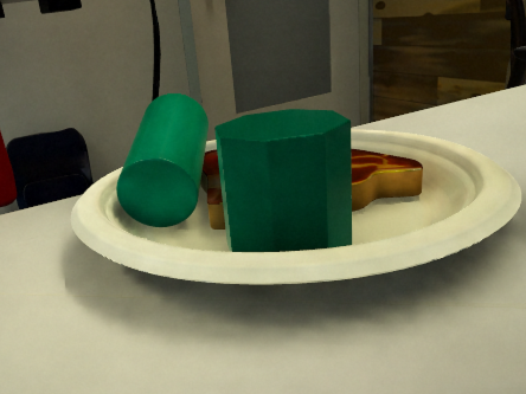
Q: What's the grasp width for the green cylinder?
A: 2.8 cm.
